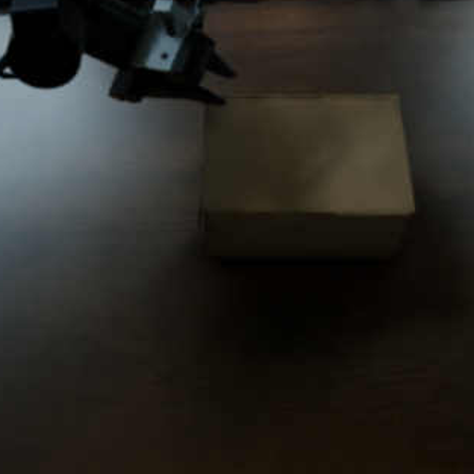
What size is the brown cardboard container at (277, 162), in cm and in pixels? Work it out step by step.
Real size ~ 19.5 cm
Opposite edges: (201, 176), (410, 176)
Apparent size = 410 - 201 = 209 px
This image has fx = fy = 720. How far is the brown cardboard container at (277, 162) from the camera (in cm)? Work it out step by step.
Distance = focal length * real size / apparent size = 720 * 19.5 / 209 = 67.2 cm
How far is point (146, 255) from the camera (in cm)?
74.7
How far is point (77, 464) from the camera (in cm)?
64.0
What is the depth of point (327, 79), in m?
0.868
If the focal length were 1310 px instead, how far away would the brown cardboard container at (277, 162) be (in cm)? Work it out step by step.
Distance = focal length * real size / apparent size = 1310 * 19.5 / 209 = 122.2 cm
